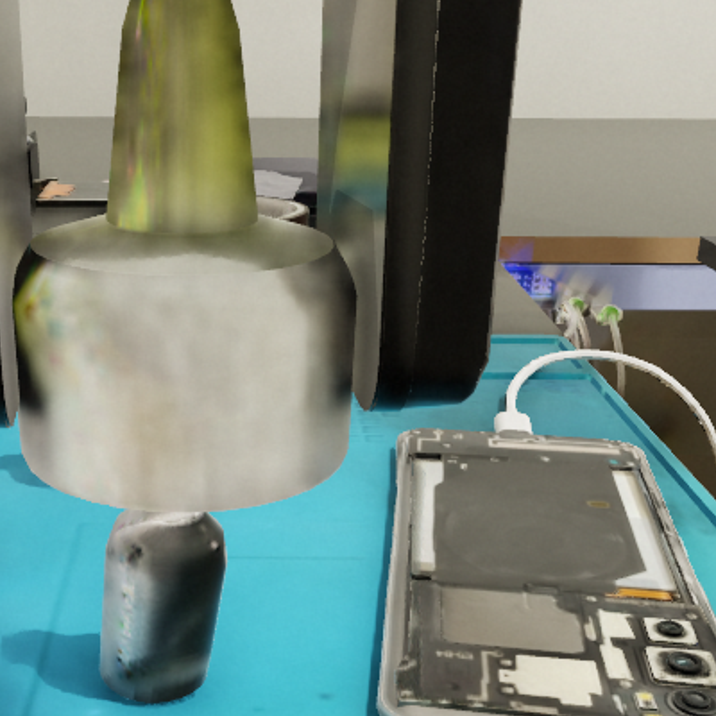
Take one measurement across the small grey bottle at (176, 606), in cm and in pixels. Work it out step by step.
Physical size ≈ 2.4 cm
Edge pixels: (102, 603), (220, 609)
Size in pixels = √((220 - 102)² + (609 - 603)²) = 118 px
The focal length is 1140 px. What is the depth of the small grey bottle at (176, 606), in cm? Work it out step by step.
Distance from the camera = focal length · physical size / size in pixels = 1140 · 2.4 / 118 = 23.2 cm
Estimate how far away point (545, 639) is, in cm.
24.2
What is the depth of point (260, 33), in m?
1.20
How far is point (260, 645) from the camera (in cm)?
25.4
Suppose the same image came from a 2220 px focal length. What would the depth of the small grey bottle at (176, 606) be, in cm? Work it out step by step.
Distance from the camera = focal length · physical size / size in pixels = 2220 · 2.4 / 118 = 45.2 cm
